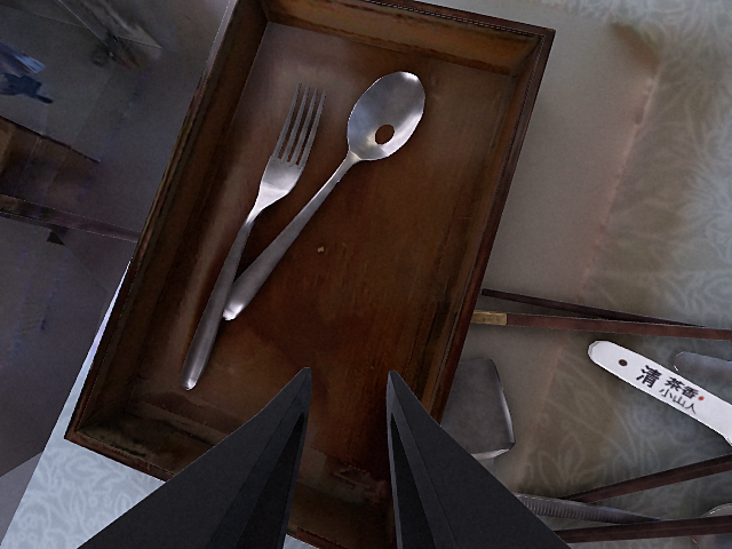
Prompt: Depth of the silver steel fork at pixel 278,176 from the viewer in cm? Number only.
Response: 16.8

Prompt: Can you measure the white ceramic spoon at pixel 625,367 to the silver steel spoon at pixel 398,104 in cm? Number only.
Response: 19.7

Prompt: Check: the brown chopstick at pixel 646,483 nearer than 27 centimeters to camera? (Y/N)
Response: Y.

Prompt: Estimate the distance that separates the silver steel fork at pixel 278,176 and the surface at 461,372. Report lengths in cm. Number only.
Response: 16.4

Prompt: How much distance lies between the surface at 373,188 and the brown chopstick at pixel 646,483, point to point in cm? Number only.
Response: 21.4

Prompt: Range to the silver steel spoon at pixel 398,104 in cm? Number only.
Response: 16.3

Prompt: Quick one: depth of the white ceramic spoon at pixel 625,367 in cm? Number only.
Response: 14.2

